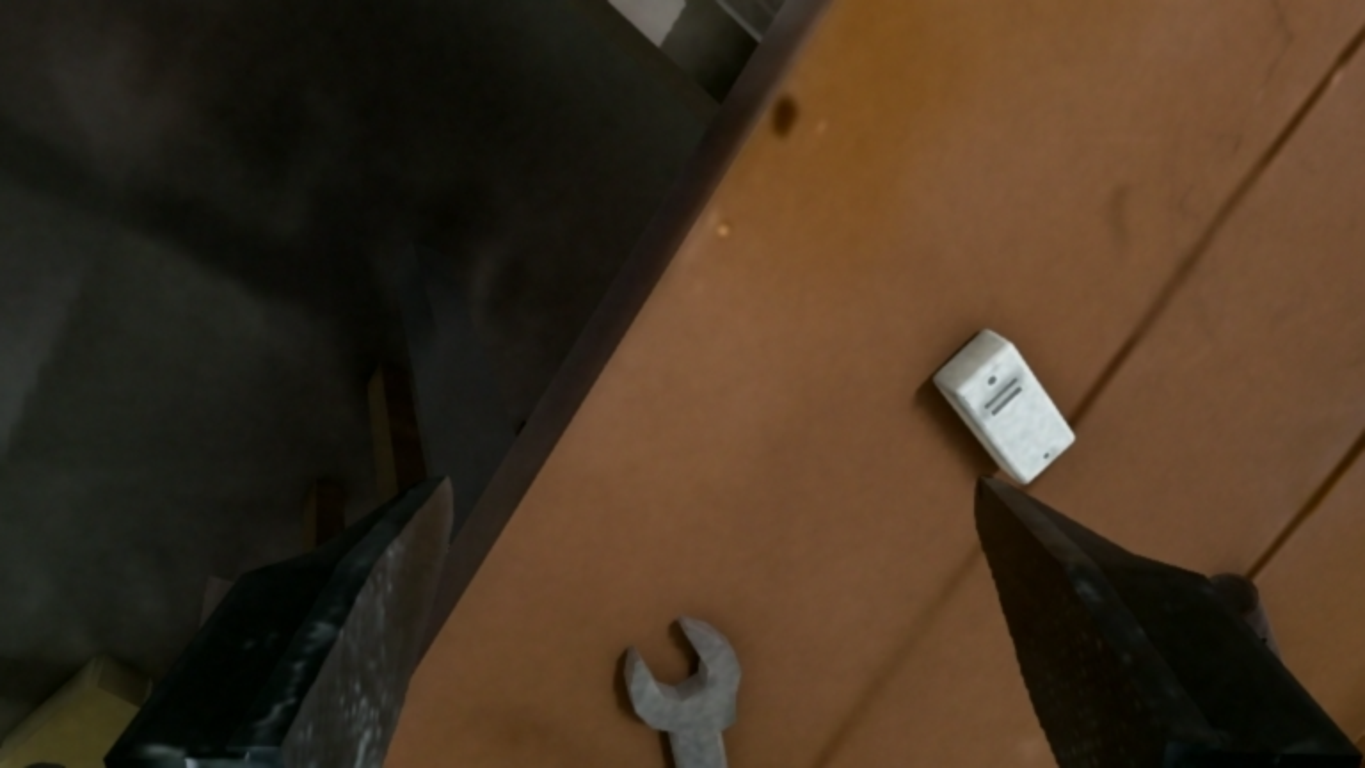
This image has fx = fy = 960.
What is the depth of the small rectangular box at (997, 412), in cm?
27.3
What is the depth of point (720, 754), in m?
0.304
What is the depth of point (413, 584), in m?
0.113
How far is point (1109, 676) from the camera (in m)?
0.087
